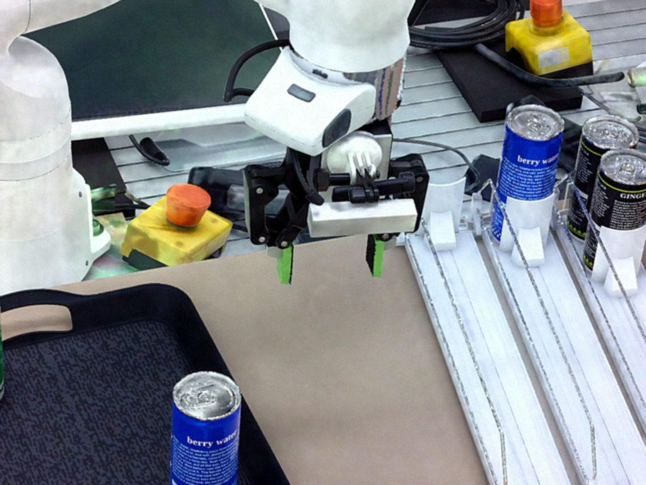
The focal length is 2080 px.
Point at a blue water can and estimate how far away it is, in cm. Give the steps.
Pixel: (538, 153)
Edge pixels: (523, 200), (537, 104)
Span in the image = sqrt((537 - 523)^2 + (200 - 104)^2) = 97 px
Real span ≈ 8.8 cm
Distance from the camera = focal length * real span / span in the image = 2080 * 8.8 / 97 = 188.7 cm
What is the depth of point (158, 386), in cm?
177.6
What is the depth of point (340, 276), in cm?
191.1
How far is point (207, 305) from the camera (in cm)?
186.7
